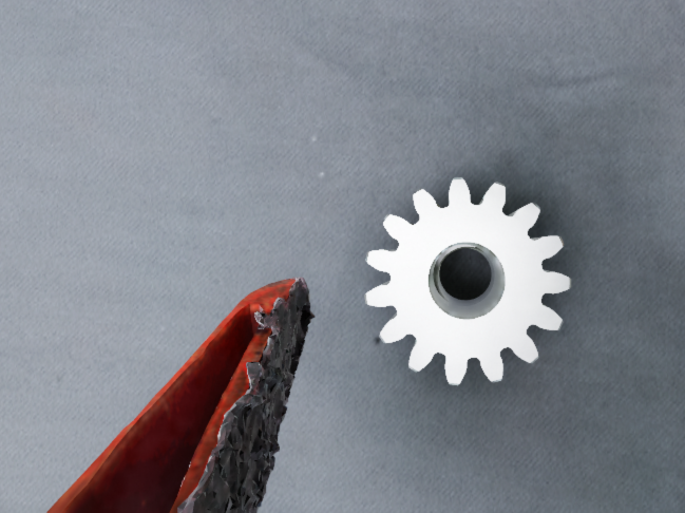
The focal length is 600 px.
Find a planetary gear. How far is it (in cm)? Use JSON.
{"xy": [454, 221], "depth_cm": 12.4}
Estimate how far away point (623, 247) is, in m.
0.17
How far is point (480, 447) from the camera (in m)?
0.17
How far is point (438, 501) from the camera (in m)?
0.17
